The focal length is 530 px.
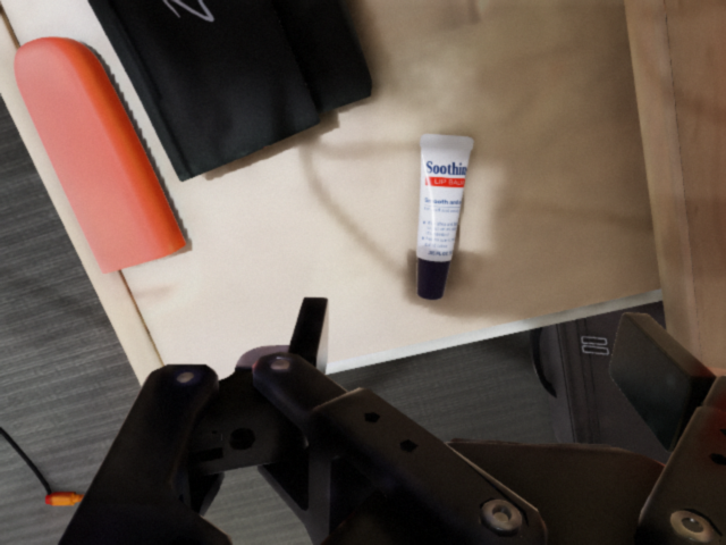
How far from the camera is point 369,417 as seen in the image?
0.298 feet

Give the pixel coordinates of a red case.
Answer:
(112, 184)

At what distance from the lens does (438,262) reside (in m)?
0.271

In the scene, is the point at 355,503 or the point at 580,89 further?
the point at 580,89

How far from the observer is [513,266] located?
0.290m

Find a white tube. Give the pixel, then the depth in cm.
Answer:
[439, 234], 26.8 cm

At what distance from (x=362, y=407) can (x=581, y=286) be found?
23.6 cm

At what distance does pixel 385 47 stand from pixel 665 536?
0.235 metres

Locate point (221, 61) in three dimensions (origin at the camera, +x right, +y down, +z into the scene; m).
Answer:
(-0.064, -0.095, 0.237)

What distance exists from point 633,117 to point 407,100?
0.112 metres

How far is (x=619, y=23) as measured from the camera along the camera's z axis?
0.247m

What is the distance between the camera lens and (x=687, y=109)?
19.0 cm

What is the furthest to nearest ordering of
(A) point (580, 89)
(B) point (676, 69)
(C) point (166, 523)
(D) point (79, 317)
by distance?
(D) point (79, 317)
(A) point (580, 89)
(B) point (676, 69)
(C) point (166, 523)

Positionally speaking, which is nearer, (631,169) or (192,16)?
(192,16)

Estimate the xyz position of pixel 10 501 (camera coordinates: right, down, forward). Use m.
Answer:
(-0.853, 0.553, 1.275)

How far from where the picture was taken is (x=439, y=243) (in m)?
0.268

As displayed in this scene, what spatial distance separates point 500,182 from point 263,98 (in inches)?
4.97

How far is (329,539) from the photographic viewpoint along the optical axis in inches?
2.96

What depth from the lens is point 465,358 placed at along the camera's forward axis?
1.090 meters
